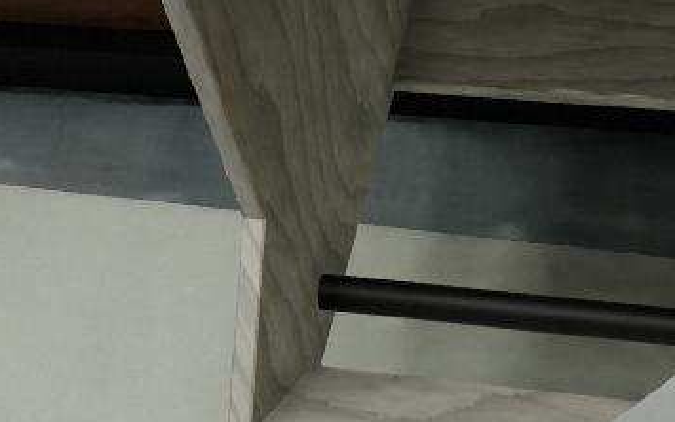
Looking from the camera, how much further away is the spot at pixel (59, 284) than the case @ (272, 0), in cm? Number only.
9.8

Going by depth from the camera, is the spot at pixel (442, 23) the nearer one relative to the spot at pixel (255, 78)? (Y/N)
N

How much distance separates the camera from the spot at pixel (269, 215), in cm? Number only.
20.3

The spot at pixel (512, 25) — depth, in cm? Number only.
25.8

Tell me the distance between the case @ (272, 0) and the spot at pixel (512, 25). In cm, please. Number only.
7.0

